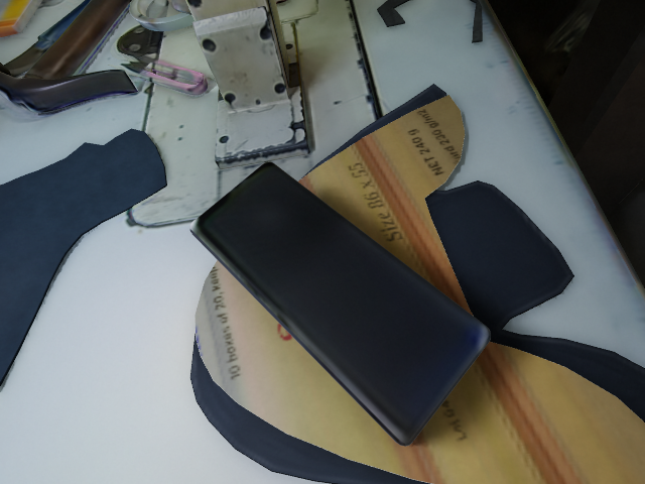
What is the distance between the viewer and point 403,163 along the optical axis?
0.234m

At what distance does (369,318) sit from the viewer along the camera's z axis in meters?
0.142

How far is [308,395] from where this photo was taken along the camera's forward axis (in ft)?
0.579

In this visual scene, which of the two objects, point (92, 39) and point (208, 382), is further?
point (92, 39)

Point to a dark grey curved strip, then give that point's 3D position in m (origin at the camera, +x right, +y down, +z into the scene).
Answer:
[397,19], at (0.062, -0.185, 0.311)

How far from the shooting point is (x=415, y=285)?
0.479ft

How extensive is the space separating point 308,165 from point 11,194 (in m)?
0.204

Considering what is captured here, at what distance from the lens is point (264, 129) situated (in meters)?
0.259

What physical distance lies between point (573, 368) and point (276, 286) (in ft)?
0.456

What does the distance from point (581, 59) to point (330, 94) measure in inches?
15.26

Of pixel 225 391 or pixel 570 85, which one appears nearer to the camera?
pixel 225 391

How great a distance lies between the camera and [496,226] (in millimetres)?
208

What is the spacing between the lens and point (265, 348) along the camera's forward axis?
0.623ft

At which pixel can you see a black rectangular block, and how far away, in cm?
(326,269), 15.3 cm

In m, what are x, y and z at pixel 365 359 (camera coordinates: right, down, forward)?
(0.015, 0.042, 0.135)

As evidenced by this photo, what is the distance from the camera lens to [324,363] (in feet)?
0.448

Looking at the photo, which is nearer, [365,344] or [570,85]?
[365,344]

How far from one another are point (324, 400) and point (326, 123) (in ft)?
0.602

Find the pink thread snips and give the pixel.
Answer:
[145,72]

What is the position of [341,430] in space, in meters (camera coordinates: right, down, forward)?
(0.008, 0.084, 0.168)
